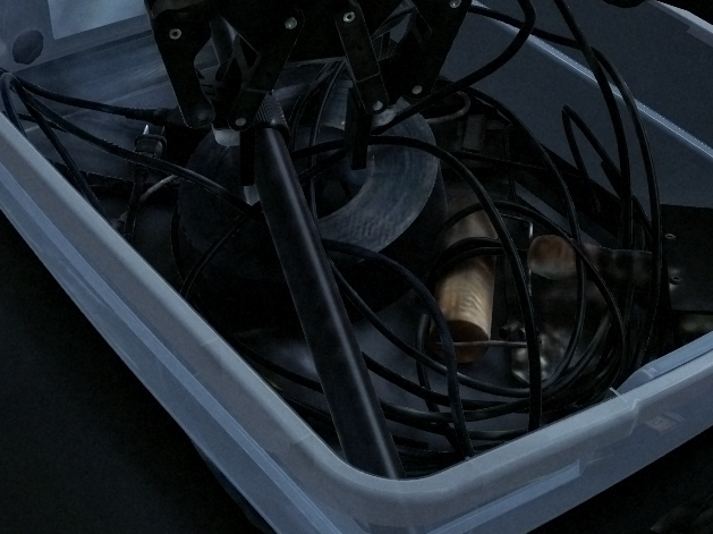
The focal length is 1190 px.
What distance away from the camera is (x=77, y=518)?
1.911 feet

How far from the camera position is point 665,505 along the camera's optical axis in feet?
2.06

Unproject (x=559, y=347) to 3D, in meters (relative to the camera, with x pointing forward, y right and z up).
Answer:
(0.689, 0.116, -0.046)

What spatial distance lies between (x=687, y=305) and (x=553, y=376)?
0.273 ft

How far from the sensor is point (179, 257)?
69.7 cm

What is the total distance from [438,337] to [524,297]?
0.15 m

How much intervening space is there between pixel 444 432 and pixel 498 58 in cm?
20.0

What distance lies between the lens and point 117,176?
0.79 m

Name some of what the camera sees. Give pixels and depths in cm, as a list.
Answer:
- black rod [330, 359]: 57.0 cm

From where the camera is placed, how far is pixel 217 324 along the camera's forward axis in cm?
66.6

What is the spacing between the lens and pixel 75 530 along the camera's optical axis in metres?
0.58

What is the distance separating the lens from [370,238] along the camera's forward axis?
65.4 cm

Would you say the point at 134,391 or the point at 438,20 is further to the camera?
the point at 134,391

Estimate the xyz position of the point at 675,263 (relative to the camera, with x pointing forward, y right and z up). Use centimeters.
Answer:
(67.0, 17.6, 0.2)

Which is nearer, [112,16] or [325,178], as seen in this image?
[325,178]

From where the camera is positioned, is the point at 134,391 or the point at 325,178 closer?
the point at 134,391

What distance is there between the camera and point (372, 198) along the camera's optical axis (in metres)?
0.67

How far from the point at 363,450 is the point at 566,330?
20.6 centimetres
